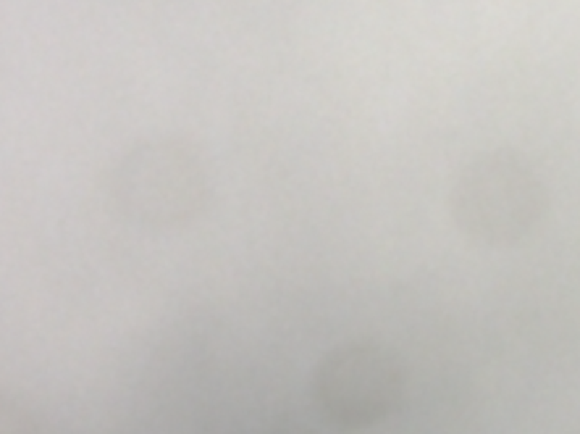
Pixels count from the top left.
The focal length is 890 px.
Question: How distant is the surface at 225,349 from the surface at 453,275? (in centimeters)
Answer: It's about 1.6cm.

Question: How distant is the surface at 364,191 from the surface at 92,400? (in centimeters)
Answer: It's about 2.3cm.

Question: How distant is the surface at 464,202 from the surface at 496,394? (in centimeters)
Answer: It's about 1.4cm.

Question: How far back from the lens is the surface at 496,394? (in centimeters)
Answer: I'd estimate 6.4cm.

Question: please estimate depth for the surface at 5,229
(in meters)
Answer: The depth is 0.057m.

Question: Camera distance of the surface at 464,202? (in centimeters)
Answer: It's roughly 6.0cm from the lens.

